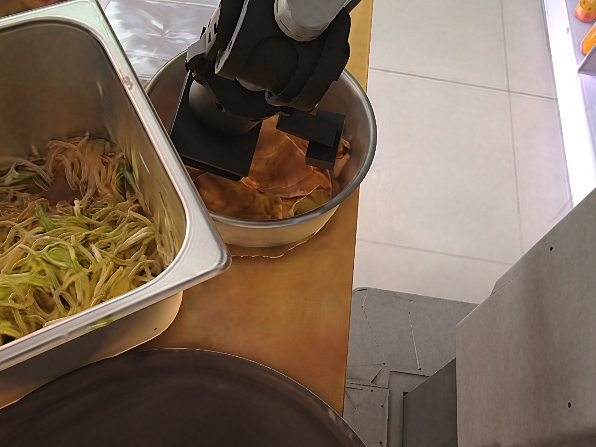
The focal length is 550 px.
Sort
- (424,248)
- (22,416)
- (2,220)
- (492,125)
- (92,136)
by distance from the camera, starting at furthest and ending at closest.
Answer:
(492,125) > (424,248) > (92,136) > (2,220) > (22,416)

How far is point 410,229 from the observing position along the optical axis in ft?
4.64

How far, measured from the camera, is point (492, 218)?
1454mm

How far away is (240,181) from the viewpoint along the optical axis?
50.7 cm

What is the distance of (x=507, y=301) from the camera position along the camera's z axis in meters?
0.57

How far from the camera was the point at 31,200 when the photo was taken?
0.49 meters

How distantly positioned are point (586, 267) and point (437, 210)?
1.03m

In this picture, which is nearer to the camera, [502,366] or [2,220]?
[2,220]

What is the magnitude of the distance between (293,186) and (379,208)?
0.92 m

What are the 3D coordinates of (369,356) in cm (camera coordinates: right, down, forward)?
(12.9, 24.2, 100.1)

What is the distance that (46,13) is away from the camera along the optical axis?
425 mm

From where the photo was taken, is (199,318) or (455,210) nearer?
(199,318)

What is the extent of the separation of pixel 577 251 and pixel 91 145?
1.430 ft

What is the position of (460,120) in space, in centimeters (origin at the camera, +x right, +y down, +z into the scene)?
(47.2, -29.8, 160.4)

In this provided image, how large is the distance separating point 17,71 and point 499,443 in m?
0.55

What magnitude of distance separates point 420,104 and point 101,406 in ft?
4.54

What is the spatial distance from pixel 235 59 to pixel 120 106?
18.2 cm

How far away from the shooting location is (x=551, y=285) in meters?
0.48

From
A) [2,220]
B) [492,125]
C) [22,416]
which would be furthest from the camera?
[492,125]

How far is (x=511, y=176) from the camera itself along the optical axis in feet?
5.00

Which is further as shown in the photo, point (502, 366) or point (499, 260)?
point (499, 260)

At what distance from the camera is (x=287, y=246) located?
48.1cm

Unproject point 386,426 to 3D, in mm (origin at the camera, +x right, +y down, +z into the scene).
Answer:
(151, 348, 945)
